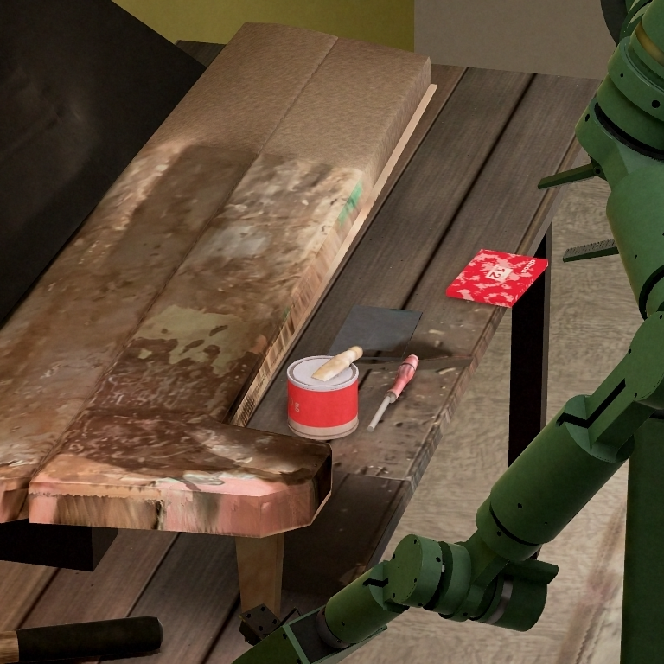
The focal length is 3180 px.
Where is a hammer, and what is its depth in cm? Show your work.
Pixel: (133, 640)
Opposite edges: (79, 622), (82, 657)
Apparent span = √((82 - 79)² + (657 - 622)²) = 35 px
Actual span ≈ 3.3 cm
Distance from the camera = focal length · actual span / apparent span = 3180 · 3.3 / 35 = 299.8 cm
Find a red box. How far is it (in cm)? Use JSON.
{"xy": [497, 280], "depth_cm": 375.1}
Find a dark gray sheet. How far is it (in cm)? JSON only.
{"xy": [369, 331], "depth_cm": 363.4}
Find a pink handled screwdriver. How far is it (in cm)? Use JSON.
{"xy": [392, 393], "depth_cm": 346.7}
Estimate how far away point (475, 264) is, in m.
3.79
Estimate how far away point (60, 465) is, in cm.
295.8
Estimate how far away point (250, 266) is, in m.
3.35
